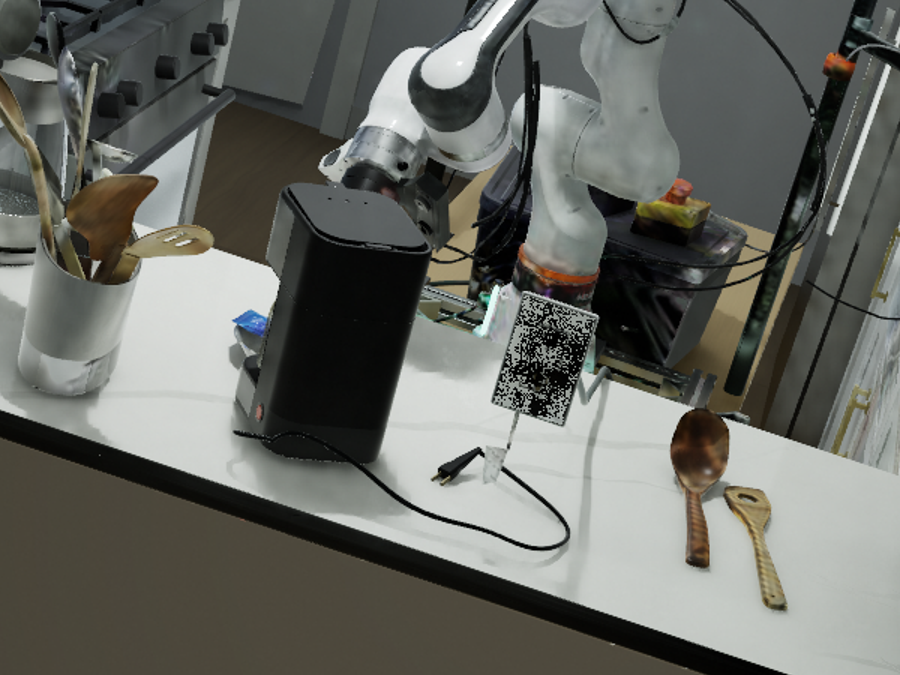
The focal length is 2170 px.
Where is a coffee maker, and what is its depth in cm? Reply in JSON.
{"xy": [326, 269], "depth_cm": 222.9}
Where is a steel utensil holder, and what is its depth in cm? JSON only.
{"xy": [62, 321], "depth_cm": 227.0}
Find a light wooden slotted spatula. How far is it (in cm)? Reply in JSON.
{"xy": [758, 513], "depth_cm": 252.1}
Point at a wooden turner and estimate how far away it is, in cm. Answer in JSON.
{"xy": [102, 213], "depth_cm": 219.4}
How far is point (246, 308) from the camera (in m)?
2.67
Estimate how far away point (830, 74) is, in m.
3.14
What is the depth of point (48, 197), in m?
2.39
